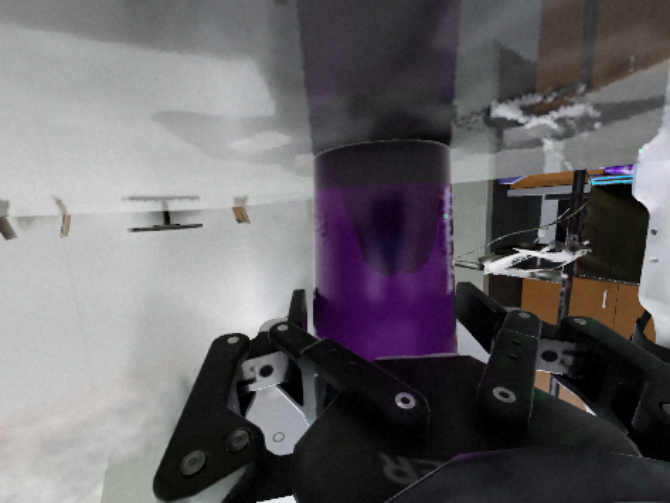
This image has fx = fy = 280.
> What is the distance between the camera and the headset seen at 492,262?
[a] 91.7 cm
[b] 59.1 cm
a
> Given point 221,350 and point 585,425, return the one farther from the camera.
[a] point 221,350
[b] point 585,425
a
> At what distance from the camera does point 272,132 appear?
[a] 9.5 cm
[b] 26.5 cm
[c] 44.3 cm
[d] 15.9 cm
a
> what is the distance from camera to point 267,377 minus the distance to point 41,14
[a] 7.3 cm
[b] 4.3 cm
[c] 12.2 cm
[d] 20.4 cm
a
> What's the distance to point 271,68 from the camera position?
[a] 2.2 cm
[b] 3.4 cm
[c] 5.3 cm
c
